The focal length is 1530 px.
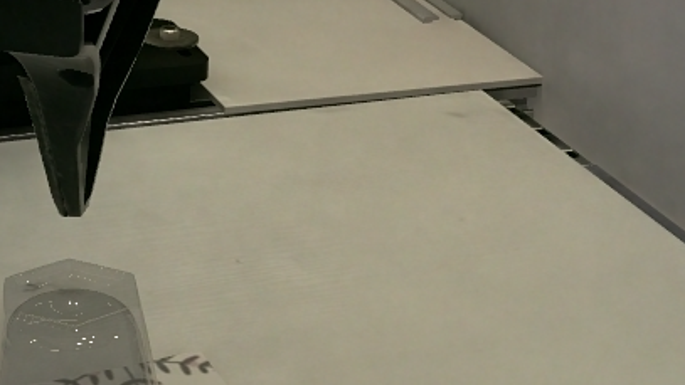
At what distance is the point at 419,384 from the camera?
22.35 inches

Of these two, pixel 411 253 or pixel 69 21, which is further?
pixel 411 253

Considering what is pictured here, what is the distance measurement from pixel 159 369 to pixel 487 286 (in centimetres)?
15.2

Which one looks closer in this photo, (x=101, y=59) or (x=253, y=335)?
(x=101, y=59)

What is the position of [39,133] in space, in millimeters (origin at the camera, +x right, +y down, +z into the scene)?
(-76, -15, 388)

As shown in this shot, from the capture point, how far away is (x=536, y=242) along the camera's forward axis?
2.224ft

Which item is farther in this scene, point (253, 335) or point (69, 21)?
point (253, 335)

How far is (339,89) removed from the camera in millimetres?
823

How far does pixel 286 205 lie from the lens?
693mm

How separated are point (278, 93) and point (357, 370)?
0.27 metres

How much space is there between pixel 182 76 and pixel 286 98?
5.8 cm

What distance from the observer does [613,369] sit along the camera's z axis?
0.59 m

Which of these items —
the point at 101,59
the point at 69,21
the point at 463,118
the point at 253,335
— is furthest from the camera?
the point at 463,118

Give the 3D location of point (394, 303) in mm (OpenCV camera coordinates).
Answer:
(21, 45, 620)

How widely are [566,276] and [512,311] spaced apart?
0.04 metres

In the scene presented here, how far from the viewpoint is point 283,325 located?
599mm

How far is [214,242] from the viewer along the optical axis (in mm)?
656

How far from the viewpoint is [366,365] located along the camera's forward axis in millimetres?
577

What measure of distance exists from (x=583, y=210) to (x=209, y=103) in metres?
0.21

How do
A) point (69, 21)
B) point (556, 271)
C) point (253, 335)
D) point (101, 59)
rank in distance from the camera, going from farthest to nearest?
point (556, 271) > point (253, 335) > point (101, 59) > point (69, 21)

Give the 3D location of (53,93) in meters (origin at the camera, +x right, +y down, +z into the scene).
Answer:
(-0.069, -0.024, 0.370)

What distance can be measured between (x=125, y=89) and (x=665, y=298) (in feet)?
0.98

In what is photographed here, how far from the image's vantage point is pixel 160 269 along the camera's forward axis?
0.63m
